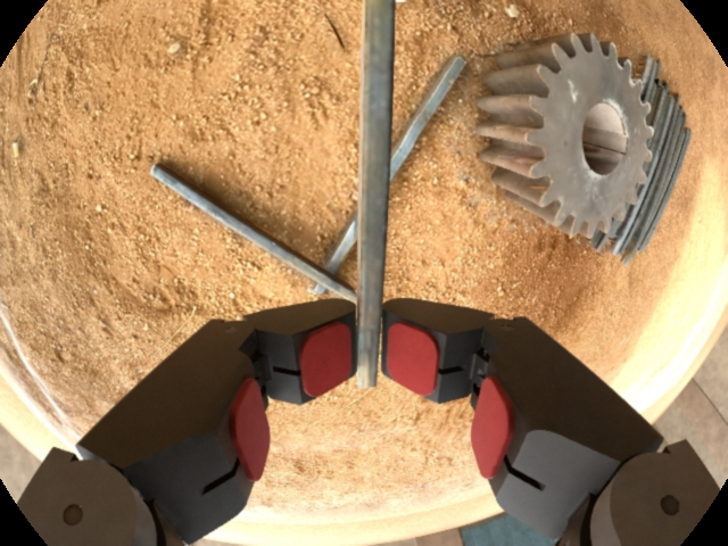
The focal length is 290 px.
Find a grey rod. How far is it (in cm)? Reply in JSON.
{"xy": [635, 224], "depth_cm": 25.8}
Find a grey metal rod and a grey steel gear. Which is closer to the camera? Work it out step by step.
Grey metal rod: at (371, 51), depth ≈ 8.2 cm
Grey steel gear: at (538, 108), depth ≈ 14.7 cm
Depths: 8.2 < 14.7
Closer to the camera: grey metal rod
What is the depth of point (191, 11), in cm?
13.8
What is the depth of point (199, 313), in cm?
28.5
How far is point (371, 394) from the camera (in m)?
0.380
